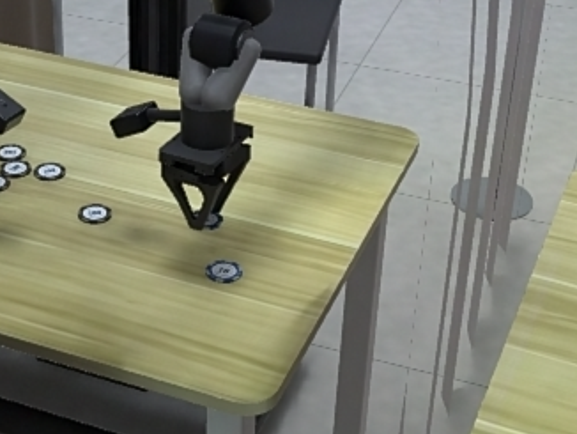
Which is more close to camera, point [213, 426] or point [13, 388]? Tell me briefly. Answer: Of point [213, 426] and point [13, 388], the one in front from the camera's view is point [213, 426].
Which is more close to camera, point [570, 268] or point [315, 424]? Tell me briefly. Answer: Of point [570, 268] and point [315, 424], the one in front from the camera's view is point [570, 268].
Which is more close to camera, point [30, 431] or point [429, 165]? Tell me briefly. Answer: Of point [30, 431] and point [429, 165], the one in front from the camera's view is point [30, 431].
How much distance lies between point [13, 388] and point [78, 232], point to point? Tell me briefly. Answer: The direct distance between point [13, 388] and point [78, 232] works out to 0.74 metres.
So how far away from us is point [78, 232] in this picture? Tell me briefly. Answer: The depth of point [78, 232] is 1.53 metres.
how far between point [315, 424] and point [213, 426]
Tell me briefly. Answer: Point [315, 424] and point [213, 426] sit about 1.05 metres from each other.
